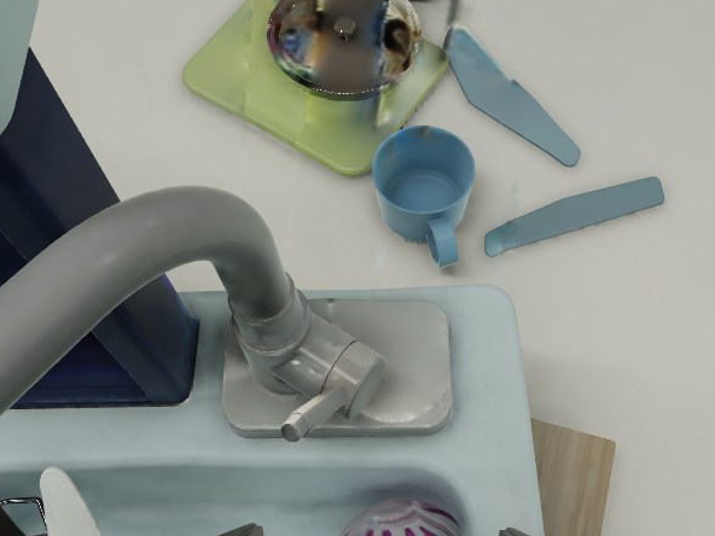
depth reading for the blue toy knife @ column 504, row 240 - 457 millimetres
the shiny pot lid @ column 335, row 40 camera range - 514 millimetres
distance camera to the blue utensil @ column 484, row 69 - 510 millimetres
